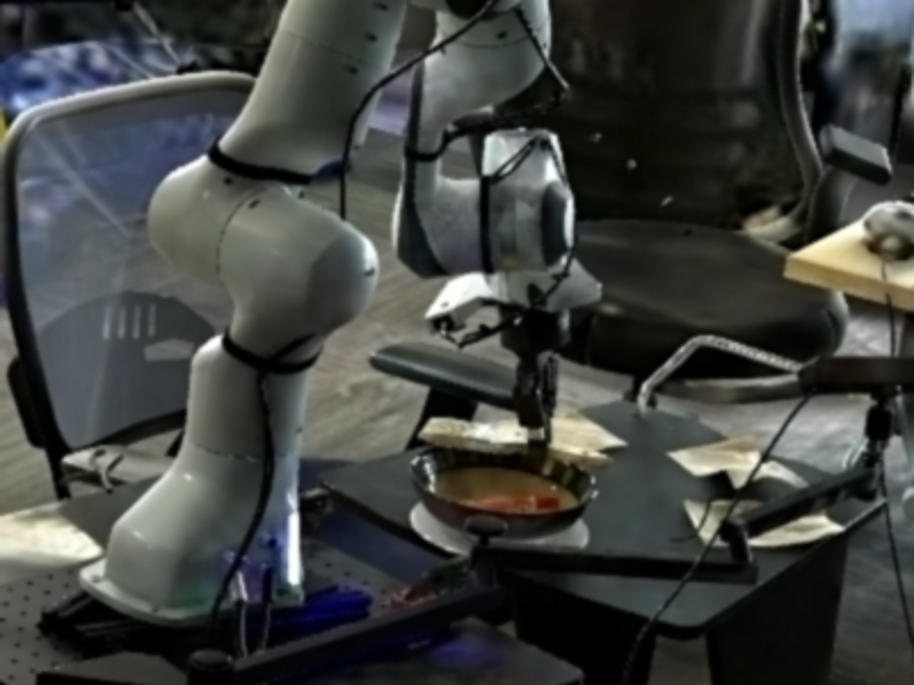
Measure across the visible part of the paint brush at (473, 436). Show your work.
Actual size ≈ 11.5 cm
Edge pixels: (422, 428), (527, 446)
Size in pixels = √((527 - 422)² + (446 - 428)²) = 107 px
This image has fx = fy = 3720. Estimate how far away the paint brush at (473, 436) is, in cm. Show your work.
Depth = focal length × actual size / size in pixels = 3720 × 11.5 / 107 = 399.8 cm
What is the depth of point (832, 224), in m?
5.665
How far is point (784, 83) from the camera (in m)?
5.722
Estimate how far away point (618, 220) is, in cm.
579.2
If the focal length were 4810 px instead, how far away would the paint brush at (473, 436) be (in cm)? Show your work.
Depth = focal length × actual size / size in pixels = 4810 × 11.5 / 107 = 517.0 cm
